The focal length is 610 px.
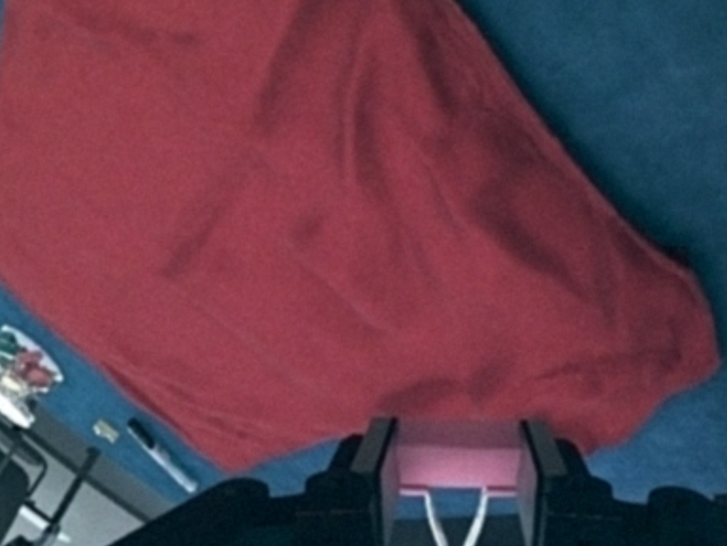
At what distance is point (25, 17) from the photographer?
0.27 meters

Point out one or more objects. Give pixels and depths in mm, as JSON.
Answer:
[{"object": "pink binder clip", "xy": [498, 450], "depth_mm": 143}]

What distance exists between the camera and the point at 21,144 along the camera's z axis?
37.1 centimetres

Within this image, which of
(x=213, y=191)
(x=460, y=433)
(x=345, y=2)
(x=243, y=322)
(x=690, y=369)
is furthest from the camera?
(x=243, y=322)

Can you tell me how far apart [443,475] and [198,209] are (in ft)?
0.76

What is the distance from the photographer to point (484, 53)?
197mm

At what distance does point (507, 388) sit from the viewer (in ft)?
1.00

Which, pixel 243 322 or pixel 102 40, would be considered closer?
pixel 102 40

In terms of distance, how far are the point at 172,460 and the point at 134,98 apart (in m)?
0.54

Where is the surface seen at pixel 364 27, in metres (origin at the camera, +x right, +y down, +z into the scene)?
(-0.003, -0.090, 0.212)

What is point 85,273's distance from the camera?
0.46 metres

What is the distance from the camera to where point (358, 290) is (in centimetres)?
30.5

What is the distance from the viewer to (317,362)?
1.276ft

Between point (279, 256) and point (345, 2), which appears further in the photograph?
point (279, 256)

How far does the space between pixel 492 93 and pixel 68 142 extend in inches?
10.45

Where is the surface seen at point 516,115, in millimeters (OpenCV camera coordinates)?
(52, -57, 207)

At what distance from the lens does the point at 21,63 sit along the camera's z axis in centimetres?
30.9

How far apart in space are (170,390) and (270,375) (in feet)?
0.47
